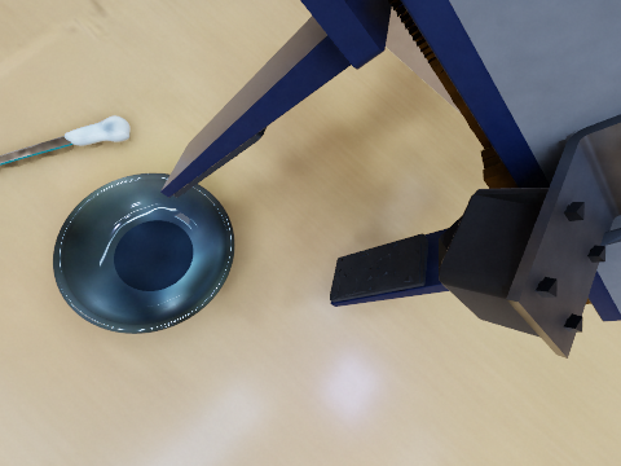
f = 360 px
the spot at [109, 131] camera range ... 235 mm
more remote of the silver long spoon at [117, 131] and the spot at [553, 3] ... The silver long spoon at [117, 131]
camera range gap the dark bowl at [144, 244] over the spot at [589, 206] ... 139 mm
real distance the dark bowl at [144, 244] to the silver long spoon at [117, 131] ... 84 mm
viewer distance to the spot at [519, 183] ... 82 mm
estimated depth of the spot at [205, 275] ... 208 mm
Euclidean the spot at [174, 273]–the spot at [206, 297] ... 32 mm
